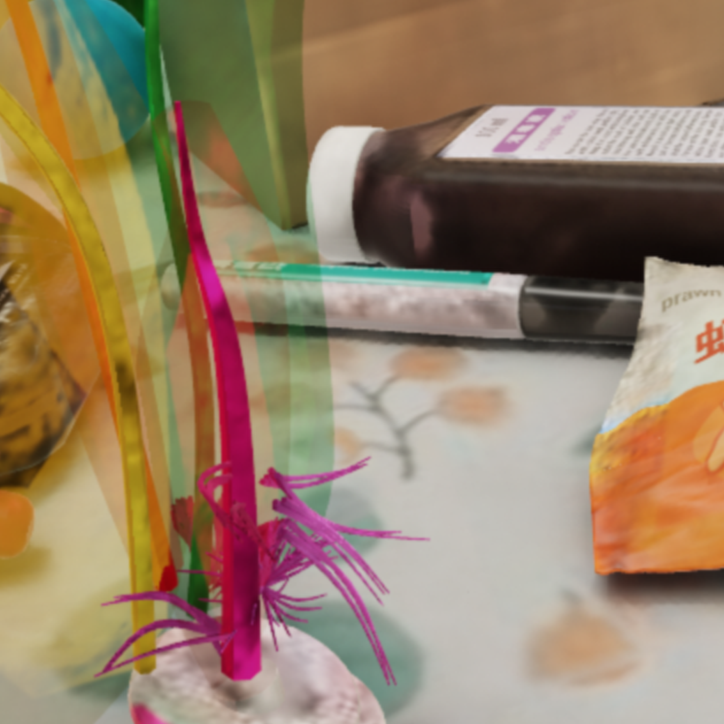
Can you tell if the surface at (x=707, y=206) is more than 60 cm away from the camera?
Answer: No.
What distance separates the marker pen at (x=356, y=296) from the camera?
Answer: The marker pen at (x=356, y=296) lies at roughly 33.7 cm from the camera.
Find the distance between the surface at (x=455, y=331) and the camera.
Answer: From the lens, the surface at (x=455, y=331) is about 33.2 cm away.
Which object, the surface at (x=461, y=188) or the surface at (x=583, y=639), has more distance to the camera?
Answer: Depth comparison of the surface at (x=461, y=188) and the surface at (x=583, y=639): the farther is the surface at (x=461, y=188).
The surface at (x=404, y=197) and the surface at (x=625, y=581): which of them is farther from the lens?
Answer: Comparing how far the surface at (x=404, y=197) and the surface at (x=625, y=581) are from the camera, the farther is the surface at (x=404, y=197).
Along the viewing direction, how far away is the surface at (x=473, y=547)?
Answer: The surface at (x=473, y=547) is at a depth of 26.3 cm.
